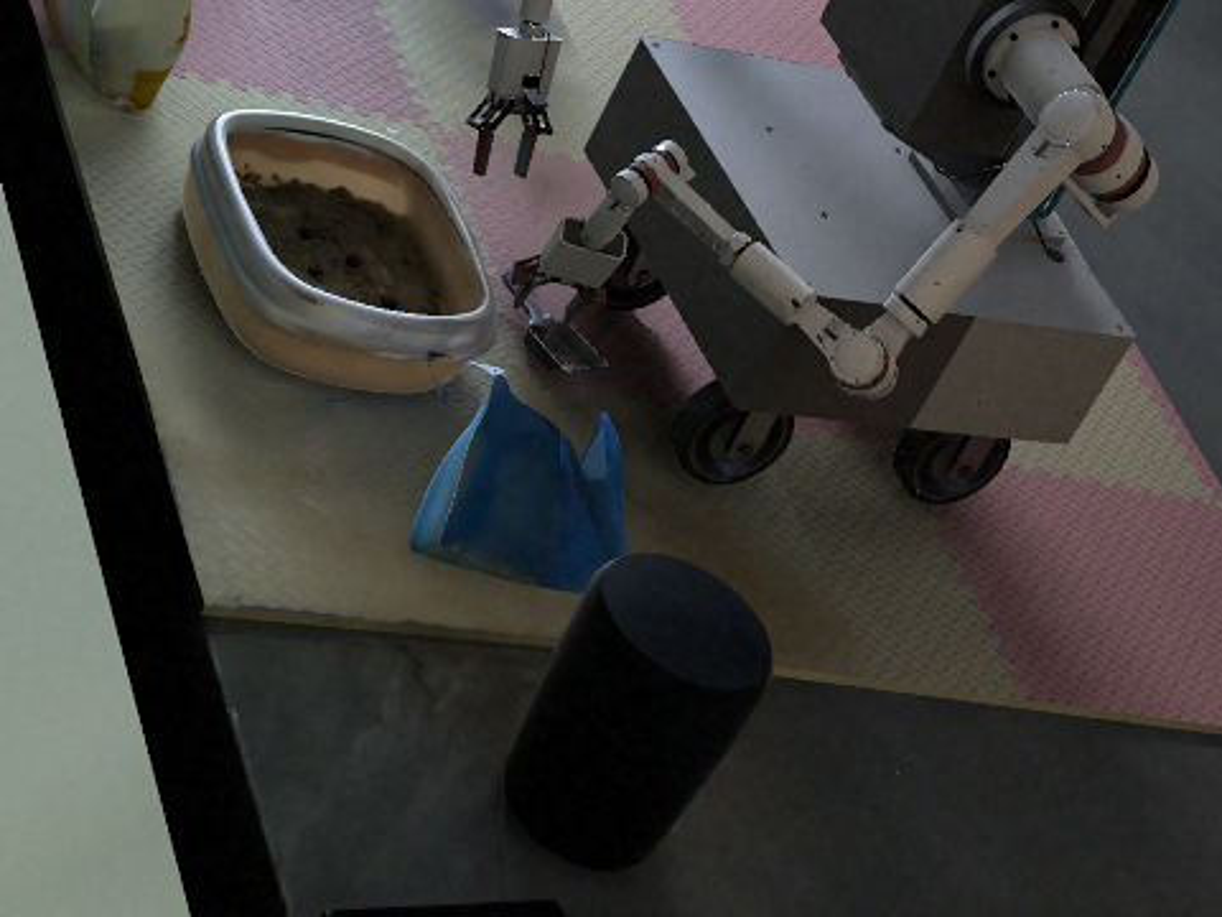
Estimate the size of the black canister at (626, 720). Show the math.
Real size ~ 36.0 cm
Endpoints: (549, 850), (714, 575)
Size in pixels = sqrt((714 - 549)**2 + (850 - 575)**2) = 321 px
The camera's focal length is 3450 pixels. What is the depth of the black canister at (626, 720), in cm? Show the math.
Distance from the camera = focal length * real size / size in pixels = 3450 * 36.0 / 321 = 386.9 cm
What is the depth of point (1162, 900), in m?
4.385
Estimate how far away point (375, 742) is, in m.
3.918
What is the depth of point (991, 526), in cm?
488.0
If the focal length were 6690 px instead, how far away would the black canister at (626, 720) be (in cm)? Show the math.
Distance from the camera = focal length * real size / size in pixels = 6690 * 36.0 / 321 = 750.3 cm
